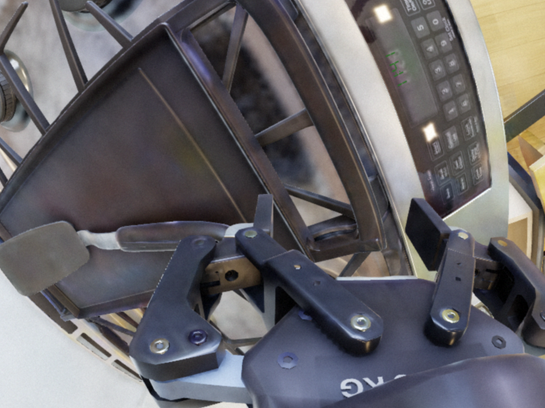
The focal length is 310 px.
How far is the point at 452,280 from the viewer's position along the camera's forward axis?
83mm

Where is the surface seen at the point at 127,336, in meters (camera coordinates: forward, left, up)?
(0.521, 0.280, -0.251)

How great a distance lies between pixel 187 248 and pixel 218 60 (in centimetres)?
23.0

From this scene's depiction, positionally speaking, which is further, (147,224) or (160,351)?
(147,224)

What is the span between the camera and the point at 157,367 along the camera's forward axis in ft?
0.208

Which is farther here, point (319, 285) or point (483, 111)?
point (483, 111)

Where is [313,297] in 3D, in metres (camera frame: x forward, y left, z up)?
(0.079, -0.011, -0.024)

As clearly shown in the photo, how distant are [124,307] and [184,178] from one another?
22.2 cm

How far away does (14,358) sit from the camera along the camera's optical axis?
0.374 metres

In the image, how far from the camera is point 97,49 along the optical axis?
0.281 metres

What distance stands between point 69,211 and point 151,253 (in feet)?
0.343

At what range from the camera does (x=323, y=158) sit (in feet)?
0.943

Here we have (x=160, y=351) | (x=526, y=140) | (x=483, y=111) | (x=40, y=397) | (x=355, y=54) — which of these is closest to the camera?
(x=160, y=351)

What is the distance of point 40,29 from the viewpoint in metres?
0.269

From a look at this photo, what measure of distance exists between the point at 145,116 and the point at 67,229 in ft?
0.571

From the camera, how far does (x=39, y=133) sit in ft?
1.158

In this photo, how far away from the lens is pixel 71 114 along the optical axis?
0.215 meters
